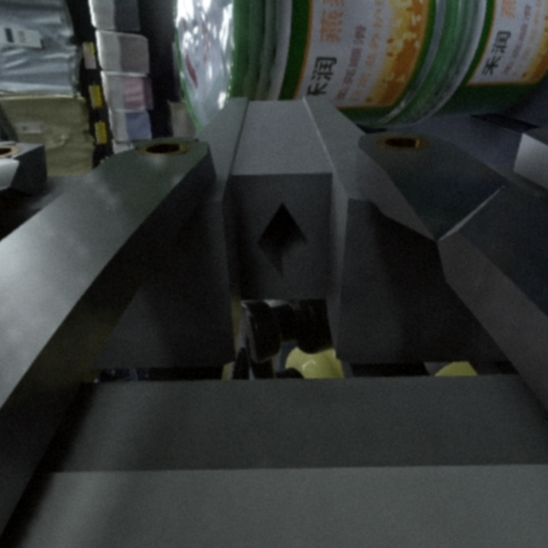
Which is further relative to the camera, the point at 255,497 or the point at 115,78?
the point at 115,78

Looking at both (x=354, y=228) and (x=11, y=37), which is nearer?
(x=354, y=228)

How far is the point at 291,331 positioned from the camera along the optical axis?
7.28 inches

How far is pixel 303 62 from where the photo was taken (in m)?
0.152

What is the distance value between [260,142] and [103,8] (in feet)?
5.270

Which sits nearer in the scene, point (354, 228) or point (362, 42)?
point (354, 228)

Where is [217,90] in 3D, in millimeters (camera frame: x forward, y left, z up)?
(159, 23, 74)

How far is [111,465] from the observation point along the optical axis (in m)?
0.019

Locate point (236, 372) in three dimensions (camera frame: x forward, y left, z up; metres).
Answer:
(0.230, 0.021, -0.055)

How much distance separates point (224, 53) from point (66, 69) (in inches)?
63.10

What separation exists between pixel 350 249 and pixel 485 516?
0.106ft

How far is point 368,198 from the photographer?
43mm

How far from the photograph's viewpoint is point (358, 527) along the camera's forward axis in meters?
0.016

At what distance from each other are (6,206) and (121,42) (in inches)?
64.54

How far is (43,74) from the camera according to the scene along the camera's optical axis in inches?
54.78

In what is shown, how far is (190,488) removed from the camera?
0.057ft

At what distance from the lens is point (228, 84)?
0.148 meters
